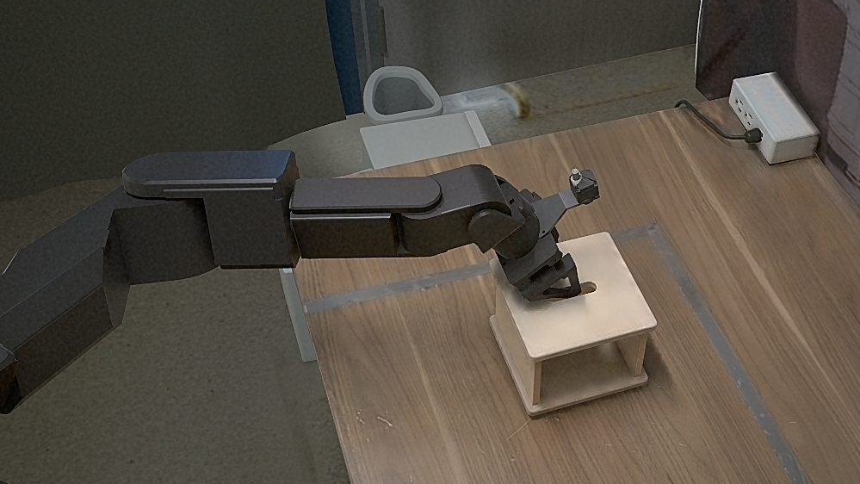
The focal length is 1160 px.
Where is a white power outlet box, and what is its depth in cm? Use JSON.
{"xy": [765, 94], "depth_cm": 164.9}
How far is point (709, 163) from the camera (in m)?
1.621
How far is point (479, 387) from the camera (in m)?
1.355
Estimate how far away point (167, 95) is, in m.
2.686
